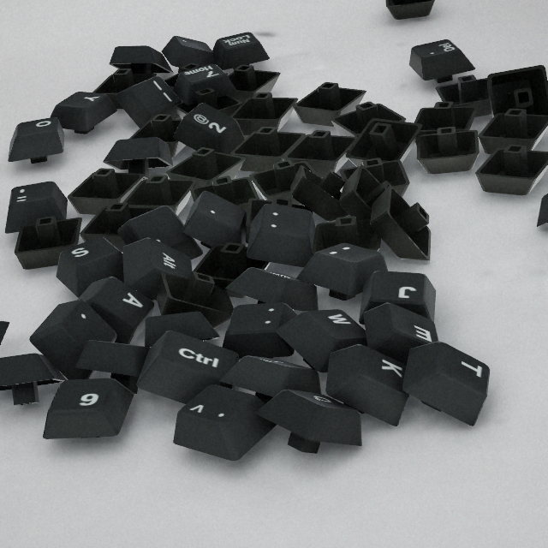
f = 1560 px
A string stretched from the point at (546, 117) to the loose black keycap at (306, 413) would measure 173 mm.
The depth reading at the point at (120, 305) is 402 mm.
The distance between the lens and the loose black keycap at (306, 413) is 340 mm.
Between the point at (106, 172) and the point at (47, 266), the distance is 42 mm.
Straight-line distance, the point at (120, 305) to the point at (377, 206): 76 mm.
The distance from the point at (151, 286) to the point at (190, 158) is 86 mm.
